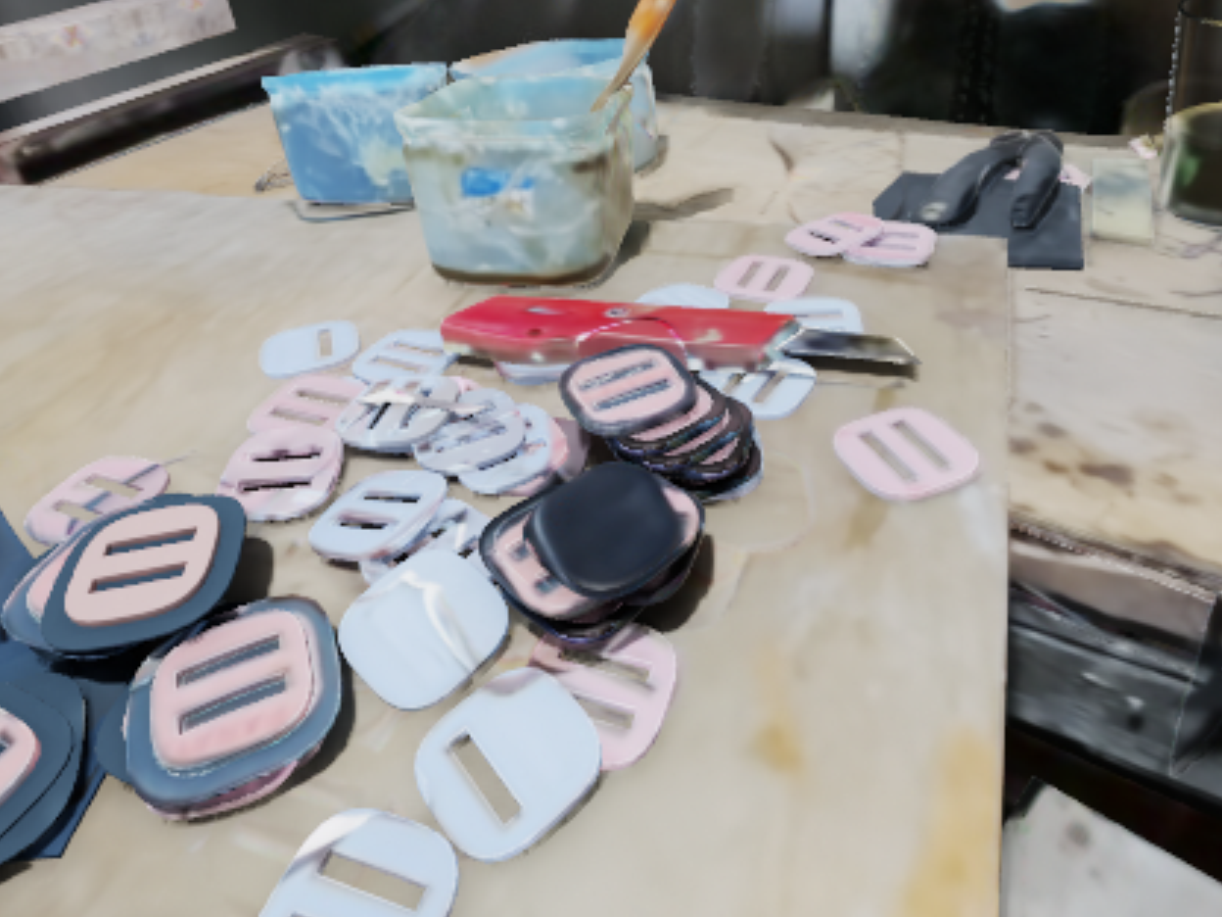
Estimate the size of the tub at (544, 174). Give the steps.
Real size ≈ 11.5 cm
Edges: (409, 180), (633, 180)
Apparent size = 633 - 409 = 224 px
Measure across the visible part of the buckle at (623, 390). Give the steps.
Real size ≈ 4.4 cm
Edges: (567, 410), (686, 370)
Apparent size = √((686 - 567)² + (410 - 370)²) = 126 px
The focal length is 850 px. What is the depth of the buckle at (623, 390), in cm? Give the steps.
Distance = focal length × real size / apparent size = 850 × 4.4 / 126 = 29.7 cm
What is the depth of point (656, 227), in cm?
47.3
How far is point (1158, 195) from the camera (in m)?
0.463
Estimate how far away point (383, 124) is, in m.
0.509
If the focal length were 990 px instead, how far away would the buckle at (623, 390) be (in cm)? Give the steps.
Distance = focal length × real size / apparent size = 990 × 4.4 / 126 = 34.6 cm
